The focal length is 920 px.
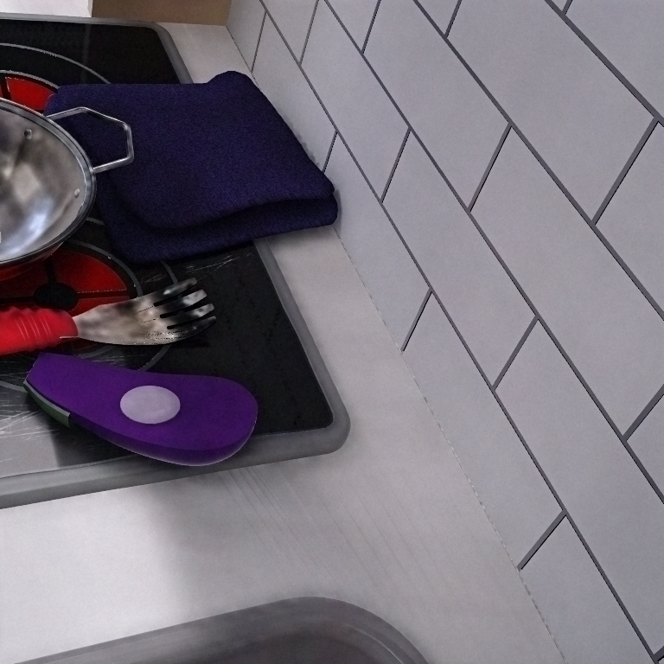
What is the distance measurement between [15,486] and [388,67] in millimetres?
205

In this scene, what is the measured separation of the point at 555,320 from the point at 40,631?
0.173 metres

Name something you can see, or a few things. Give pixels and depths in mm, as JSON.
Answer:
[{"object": "purple toy eggplant", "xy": [190, 418], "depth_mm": 289}, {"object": "dark blue folded cloth", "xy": [193, 182], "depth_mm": 382}, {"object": "silver metal pan", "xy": [28, 234], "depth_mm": 343}]

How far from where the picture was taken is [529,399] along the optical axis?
295 mm

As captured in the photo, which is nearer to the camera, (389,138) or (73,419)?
(73,419)

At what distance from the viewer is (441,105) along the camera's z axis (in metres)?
0.325

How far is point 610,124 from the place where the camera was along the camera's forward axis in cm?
25.2

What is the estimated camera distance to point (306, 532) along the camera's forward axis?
297 mm

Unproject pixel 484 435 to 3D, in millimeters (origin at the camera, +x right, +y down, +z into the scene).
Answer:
(53, 36, 319)

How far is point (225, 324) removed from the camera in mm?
345

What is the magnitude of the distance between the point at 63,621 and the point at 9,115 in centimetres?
19.5

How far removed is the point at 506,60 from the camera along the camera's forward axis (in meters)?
0.290

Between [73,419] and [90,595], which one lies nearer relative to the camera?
[90,595]

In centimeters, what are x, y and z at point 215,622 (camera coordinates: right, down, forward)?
(-3.3, 8.2, 26.0)

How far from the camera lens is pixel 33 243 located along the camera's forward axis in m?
0.338

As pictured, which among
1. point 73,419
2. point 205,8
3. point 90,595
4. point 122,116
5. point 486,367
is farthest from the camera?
point 205,8

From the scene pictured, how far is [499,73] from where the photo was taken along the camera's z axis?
29.4 centimetres

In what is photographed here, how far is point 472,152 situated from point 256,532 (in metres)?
0.144
